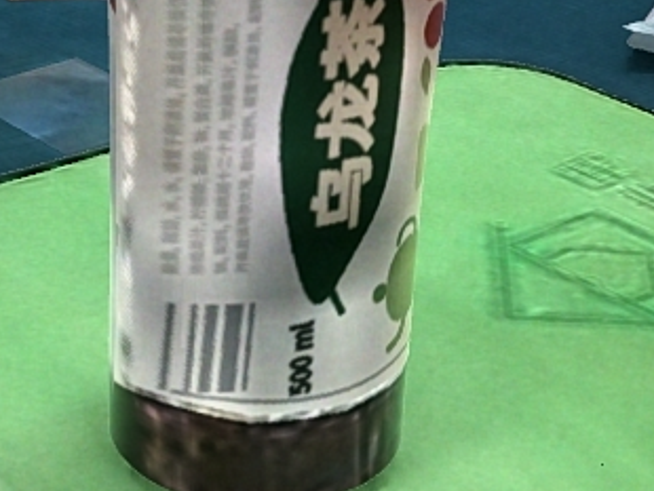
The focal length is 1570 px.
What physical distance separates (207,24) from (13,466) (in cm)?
11.6

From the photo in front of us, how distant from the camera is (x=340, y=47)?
0.281 meters

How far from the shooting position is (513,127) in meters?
0.524

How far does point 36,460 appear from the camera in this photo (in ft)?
1.129

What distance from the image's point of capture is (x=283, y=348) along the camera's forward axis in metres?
0.309

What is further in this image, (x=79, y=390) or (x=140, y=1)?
(x=79, y=390)

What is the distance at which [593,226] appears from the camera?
461 millimetres

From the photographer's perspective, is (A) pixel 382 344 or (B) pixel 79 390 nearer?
(A) pixel 382 344

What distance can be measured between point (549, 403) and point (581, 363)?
22 mm

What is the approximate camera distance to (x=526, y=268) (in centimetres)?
43.5

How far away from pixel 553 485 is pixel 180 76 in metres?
0.129

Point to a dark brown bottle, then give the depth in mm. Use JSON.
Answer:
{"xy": [304, 30], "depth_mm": 278}

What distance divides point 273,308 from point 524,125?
0.240m

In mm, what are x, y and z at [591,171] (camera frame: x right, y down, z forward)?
(84, -23, 496)

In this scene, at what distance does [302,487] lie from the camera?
326 millimetres

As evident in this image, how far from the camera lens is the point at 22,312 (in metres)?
0.398

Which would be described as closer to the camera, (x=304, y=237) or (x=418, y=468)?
(x=304, y=237)

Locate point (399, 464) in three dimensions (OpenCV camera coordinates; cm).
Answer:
(1.6, 4.9, 35.0)
